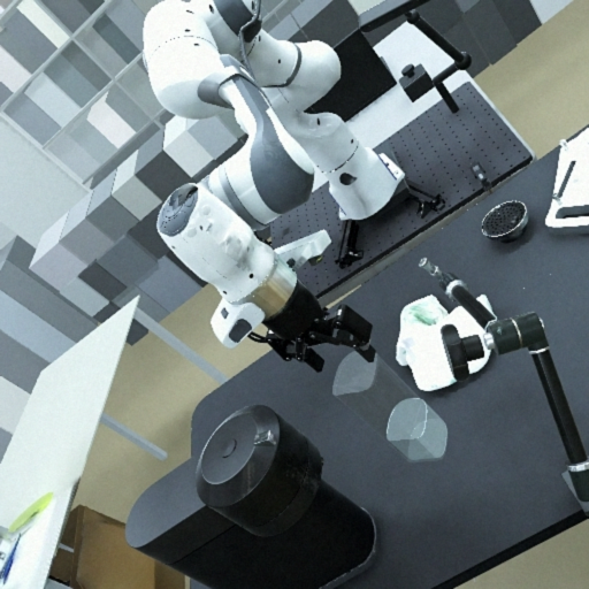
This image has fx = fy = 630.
point x=511, y=134 to the black round perforated dish near x=514, y=213 straight line - 12.0 inches.
depth at the black round perforated dish near x=514, y=213 - 46.8 inches.
the black coffee machine near x=221, y=538 depth estimate - 34.1 inches.
camera depth of point x=221, y=94 - 33.4 inches.
point x=388, y=507-point x=566, y=482 closer to camera - Point x=566, y=482.
distance from camera to point x=324, y=431 - 47.3 inches.
dist the black coffee machine near x=221, y=538 to point x=436, y=217 - 32.9 inches.
